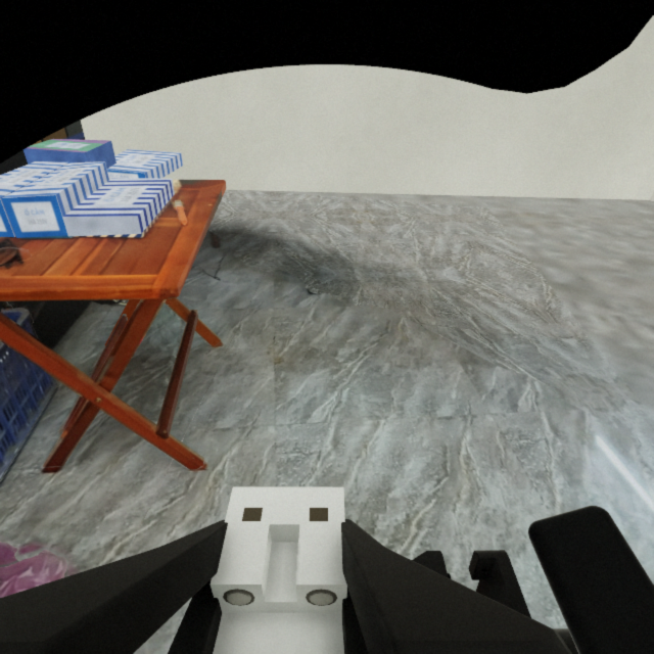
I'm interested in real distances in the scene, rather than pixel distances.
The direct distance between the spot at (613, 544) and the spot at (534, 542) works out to 19mm.
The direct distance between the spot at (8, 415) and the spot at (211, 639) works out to 1167mm.
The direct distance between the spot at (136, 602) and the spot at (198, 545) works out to 25mm.
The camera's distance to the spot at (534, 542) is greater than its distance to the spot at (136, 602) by 58mm.
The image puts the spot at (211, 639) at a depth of 94mm.
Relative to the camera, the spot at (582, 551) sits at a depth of 111mm.
